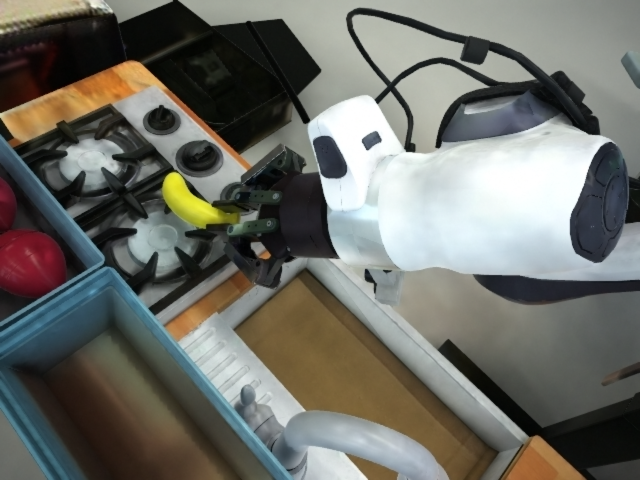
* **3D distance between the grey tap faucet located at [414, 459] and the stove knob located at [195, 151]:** 0.44m
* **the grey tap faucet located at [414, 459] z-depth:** 0.26m
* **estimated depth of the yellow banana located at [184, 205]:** 0.48m
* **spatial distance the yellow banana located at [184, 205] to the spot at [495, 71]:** 1.60m
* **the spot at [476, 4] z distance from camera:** 1.96m
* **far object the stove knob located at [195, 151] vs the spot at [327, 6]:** the spot at [327, 6]
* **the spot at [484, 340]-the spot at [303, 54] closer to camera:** the spot at [484, 340]
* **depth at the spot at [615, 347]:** 1.21m
